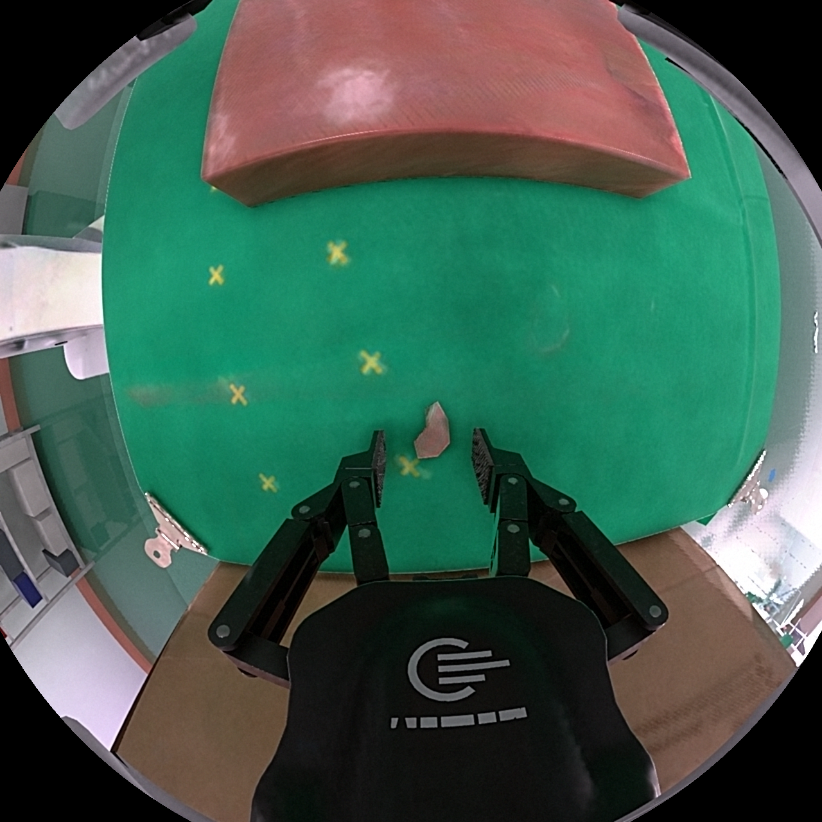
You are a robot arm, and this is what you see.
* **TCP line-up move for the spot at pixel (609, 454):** 12.3 centimetres right / 1.8 centimetres down
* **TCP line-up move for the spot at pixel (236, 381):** 11.5 centimetres left / 3.0 centimetres up
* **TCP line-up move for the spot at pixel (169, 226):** 17.0 centimetres left / 13.7 centimetres up
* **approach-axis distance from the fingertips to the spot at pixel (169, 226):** 3.3 centimetres
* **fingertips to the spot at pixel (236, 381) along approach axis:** 1.9 centimetres
